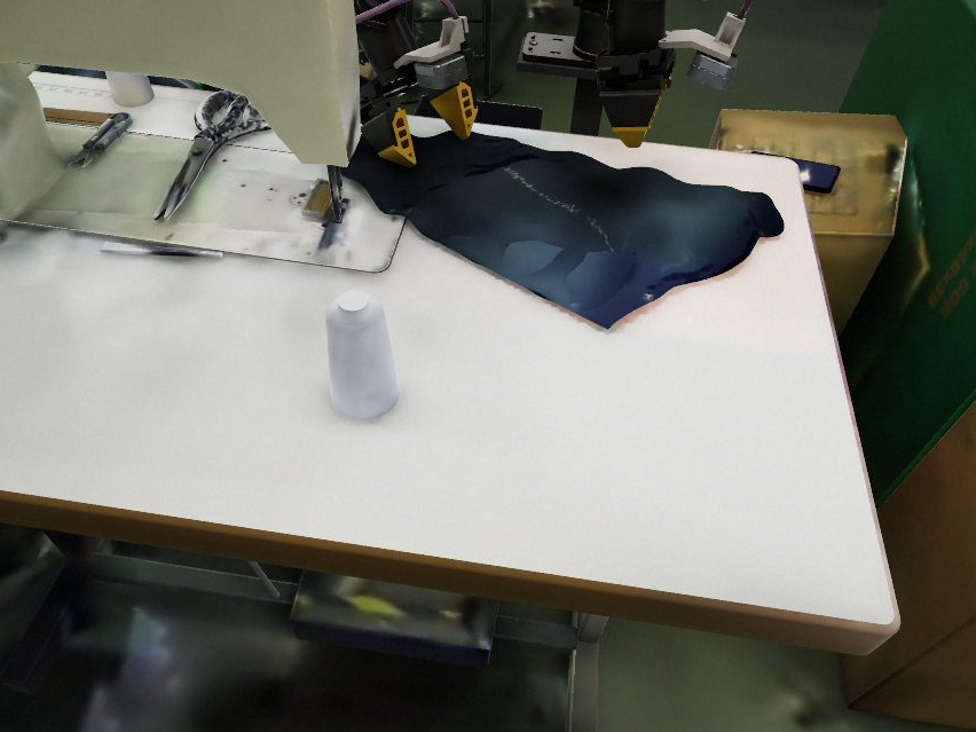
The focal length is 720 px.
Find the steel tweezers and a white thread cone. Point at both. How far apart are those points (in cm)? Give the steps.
Steel tweezers: at (113, 248), depth ≈ 70.6 cm
White thread cone: at (372, 396), depth ≈ 57.1 cm
Offset across the image ≈ 31.1 cm
Depth offset = 70.6 - 57.1 = 13.5 cm
Distance = √(offset across the image² + depth offset²) = √(31.1² + 13.5²) = 33.9 cm
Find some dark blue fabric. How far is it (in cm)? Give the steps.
Pixel: (569, 201)
Edges: (364, 188), (728, 270)
Size in the image = √((728 - 364)² + (270 - 188)²) = 373 px
Physical size ≈ 39.3 cm
Depth = focal length × physical size / size in the image = 720 × 39.3 / 373 = 75.9 cm
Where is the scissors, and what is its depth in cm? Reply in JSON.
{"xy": [213, 132], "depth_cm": 83.9}
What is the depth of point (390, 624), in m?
1.174
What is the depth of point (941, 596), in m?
0.993
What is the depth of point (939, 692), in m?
1.100
